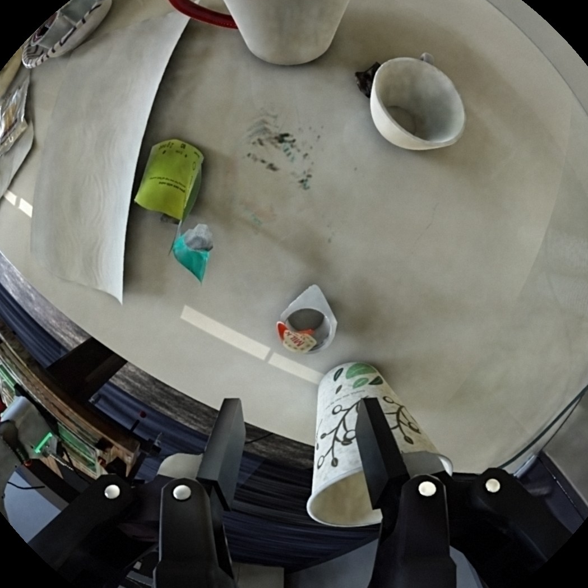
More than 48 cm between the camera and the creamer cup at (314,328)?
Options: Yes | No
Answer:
No
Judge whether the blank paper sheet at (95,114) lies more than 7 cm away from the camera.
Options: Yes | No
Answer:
Yes
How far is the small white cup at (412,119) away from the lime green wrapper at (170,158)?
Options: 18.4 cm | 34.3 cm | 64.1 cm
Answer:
18.4 cm
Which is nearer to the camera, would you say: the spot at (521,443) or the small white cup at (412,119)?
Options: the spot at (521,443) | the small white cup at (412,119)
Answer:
the small white cup at (412,119)
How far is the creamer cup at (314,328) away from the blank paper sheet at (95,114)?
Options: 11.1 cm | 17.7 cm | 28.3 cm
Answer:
28.3 cm
